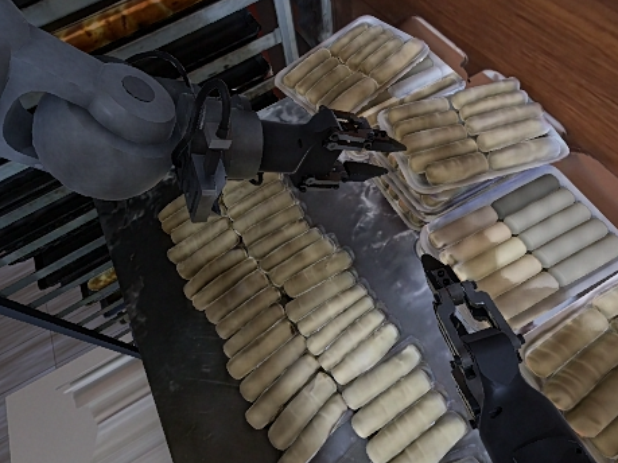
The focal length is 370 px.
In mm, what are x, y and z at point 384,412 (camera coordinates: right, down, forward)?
(82, 194, 403)

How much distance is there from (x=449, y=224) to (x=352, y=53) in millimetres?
297

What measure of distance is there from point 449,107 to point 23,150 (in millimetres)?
446

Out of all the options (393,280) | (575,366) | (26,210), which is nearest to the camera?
(575,366)

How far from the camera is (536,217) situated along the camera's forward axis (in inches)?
16.23

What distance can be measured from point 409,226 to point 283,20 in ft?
1.204

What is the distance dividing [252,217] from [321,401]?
25.7 cm

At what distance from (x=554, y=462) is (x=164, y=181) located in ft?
1.960

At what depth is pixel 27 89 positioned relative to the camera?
219 millimetres

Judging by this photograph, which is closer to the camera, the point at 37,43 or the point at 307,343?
the point at 37,43

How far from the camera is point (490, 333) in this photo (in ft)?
0.772

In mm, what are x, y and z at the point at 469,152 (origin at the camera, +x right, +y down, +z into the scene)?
(193, -95, 433)

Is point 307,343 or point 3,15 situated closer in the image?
point 3,15

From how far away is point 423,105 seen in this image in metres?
0.464

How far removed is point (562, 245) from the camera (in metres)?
0.393

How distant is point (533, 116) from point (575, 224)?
0.143 m

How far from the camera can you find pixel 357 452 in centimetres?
40.9

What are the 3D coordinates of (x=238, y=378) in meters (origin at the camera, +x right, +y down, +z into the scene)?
(-0.082, 0.174, 0.448)

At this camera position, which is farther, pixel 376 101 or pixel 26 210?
pixel 26 210

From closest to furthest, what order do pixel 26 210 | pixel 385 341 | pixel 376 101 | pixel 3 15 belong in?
pixel 3 15
pixel 385 341
pixel 376 101
pixel 26 210

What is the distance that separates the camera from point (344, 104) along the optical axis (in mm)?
492

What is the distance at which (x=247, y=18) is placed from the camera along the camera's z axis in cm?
62.0

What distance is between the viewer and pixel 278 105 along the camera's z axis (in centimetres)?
66.3
